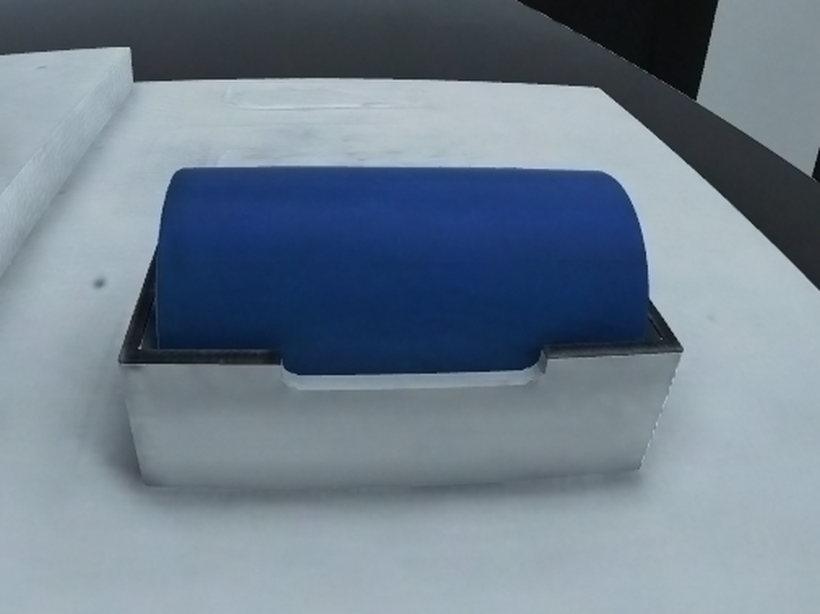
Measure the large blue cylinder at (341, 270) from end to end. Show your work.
Actual size ≈ 5.7 cm
Edges: (155, 270), (647, 270)
Size in the image = 647 − 155 = 492 px
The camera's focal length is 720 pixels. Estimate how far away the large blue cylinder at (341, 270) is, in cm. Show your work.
Depth = focal length × actual size / size in the image = 720 × 5.7 / 492 = 8.3 cm
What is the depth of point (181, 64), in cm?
28.6
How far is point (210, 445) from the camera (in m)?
0.08
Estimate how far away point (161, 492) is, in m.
0.09
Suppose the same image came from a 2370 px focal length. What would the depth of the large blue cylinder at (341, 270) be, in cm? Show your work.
Depth = focal length × actual size / size in the image = 2370 × 5.7 / 492 = 27.5 cm
